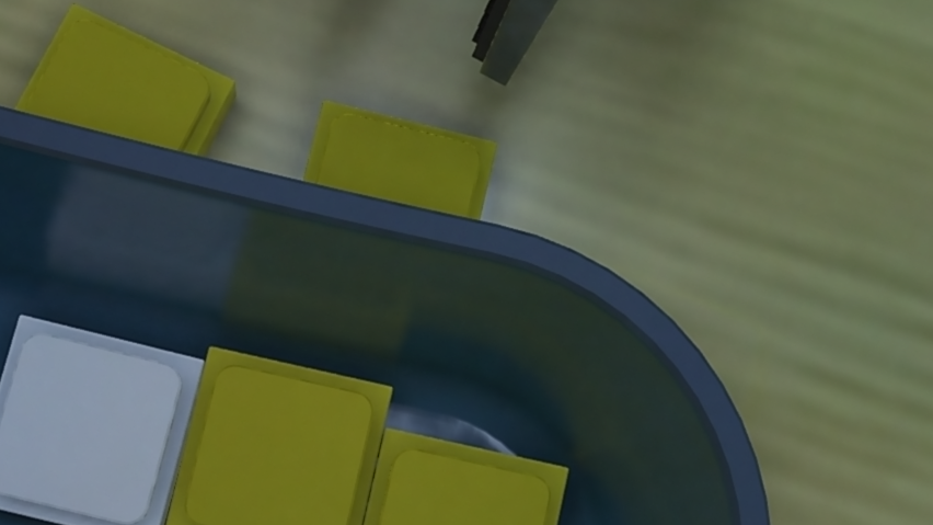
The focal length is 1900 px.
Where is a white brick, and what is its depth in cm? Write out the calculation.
Pixel: (65, 449)
Edges: (62, 524), (109, 336)
Size in pixels = sqrt((109 - 62)^2 + (524 - 336)^2) = 194 px
Real size ≈ 3.1 cm
Depth = focal length * real size / size in pixels = 1900 * 3.1 / 194 = 30.4 cm
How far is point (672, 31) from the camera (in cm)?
35.0
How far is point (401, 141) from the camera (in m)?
0.325
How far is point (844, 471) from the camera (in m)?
0.337
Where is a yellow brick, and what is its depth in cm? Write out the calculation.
Pixel: (251, 451)
Edges: (187, 439), (372, 480)
Size in pixels = sqrt((372 - 187)^2 + (480 - 439)^2) = 189 px
Real size ≈ 3.1 cm
Depth = focal length * real size / size in pixels = 1900 * 3.1 / 189 = 31.2 cm
